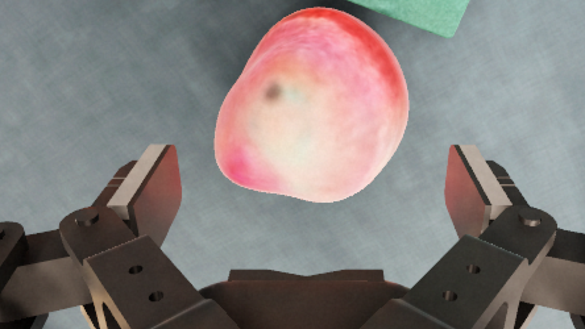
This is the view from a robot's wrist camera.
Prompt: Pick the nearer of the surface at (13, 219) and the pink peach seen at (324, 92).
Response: the pink peach seen at (324, 92)

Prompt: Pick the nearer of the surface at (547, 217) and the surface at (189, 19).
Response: the surface at (547, 217)

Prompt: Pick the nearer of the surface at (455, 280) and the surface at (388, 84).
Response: the surface at (455, 280)

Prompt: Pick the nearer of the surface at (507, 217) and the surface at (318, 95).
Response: the surface at (507, 217)

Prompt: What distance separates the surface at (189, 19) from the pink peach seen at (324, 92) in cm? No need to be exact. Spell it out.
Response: ten centimetres

